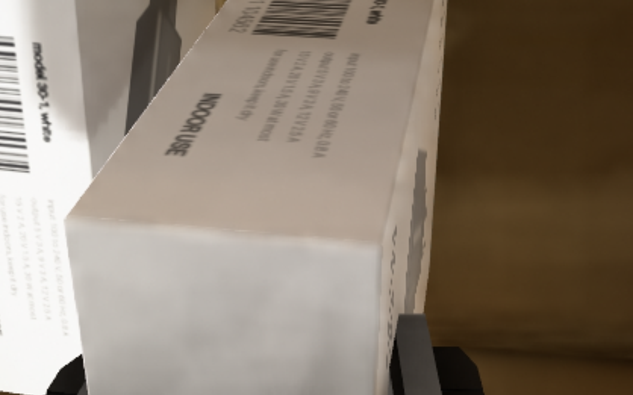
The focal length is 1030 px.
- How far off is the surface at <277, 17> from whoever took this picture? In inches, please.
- approximately 7 inches
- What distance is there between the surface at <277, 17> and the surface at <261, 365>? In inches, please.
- approximately 3 inches
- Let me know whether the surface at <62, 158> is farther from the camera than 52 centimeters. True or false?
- false
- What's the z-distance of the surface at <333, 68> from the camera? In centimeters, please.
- approximately 16 centimeters
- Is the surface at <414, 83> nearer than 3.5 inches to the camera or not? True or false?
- false
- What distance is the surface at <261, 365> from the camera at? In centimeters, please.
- approximately 13 centimeters
